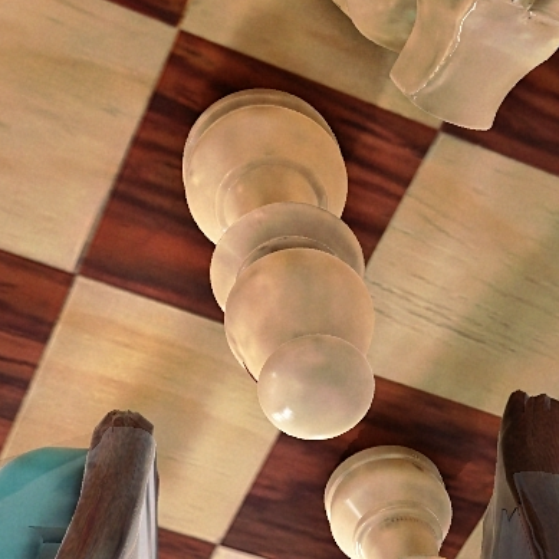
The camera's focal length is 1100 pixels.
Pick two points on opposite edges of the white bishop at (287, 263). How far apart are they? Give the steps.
Physical span ~ 1.3 cm
Endpoints: (211, 285), (358, 243)
Span in pixels = sqrt((358 - 211)**2 + (285 - 243)**2) = 153 px
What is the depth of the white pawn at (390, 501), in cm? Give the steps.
Physical span ~ 1.5 cm
Endpoints: (324, 501), (450, 501)
Span in pixels = 450 - 324 = 126 px
Distance from the camera = focal length * physical span / span in pixels = 1100 * 1.5 / 126 = 13.1 cm
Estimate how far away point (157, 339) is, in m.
0.128
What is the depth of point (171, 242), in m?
0.123
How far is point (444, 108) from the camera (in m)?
0.084
